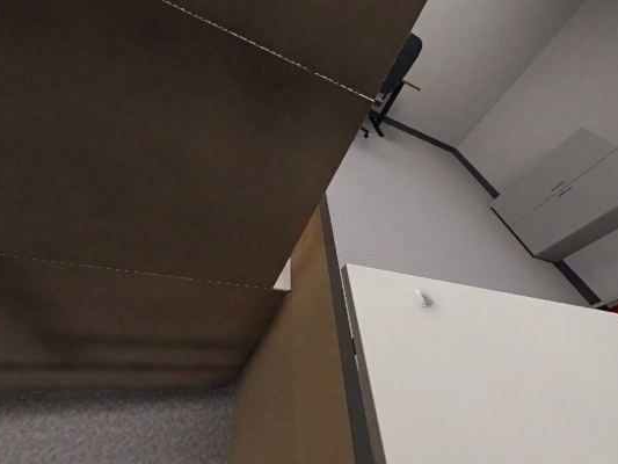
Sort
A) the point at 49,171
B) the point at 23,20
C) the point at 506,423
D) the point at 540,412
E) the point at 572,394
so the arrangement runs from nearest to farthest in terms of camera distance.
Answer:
the point at 23,20, the point at 49,171, the point at 506,423, the point at 540,412, the point at 572,394

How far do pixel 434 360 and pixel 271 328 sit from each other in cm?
30.6

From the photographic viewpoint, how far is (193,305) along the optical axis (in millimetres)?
409

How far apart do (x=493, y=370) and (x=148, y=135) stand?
2.102 ft

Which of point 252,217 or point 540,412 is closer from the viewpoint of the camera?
point 252,217

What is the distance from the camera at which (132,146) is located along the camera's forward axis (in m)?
0.206

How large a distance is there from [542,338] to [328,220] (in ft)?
2.158

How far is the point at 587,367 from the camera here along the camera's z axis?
561 millimetres

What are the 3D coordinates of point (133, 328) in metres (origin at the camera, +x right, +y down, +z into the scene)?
(-0.319, 0.178, 0.457)

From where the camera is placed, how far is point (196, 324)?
46.2 centimetres

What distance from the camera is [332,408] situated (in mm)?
214

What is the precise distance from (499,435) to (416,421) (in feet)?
0.515

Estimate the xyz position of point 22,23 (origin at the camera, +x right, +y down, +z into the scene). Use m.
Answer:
(-0.166, -0.121, 0.149)

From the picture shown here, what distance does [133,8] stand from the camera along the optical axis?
14.6 centimetres

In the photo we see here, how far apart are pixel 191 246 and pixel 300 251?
0.538 ft

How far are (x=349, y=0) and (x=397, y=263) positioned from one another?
1.658 metres

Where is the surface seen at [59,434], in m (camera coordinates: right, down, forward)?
(-0.647, 0.528, 0.660)

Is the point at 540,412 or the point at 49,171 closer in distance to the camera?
the point at 49,171

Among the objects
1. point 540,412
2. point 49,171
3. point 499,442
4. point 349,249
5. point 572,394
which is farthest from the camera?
point 349,249

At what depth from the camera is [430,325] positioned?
0.462m

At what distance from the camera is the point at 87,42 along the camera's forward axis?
6.15 inches

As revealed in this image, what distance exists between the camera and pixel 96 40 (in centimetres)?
15.5

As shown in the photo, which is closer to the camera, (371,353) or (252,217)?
(252,217)
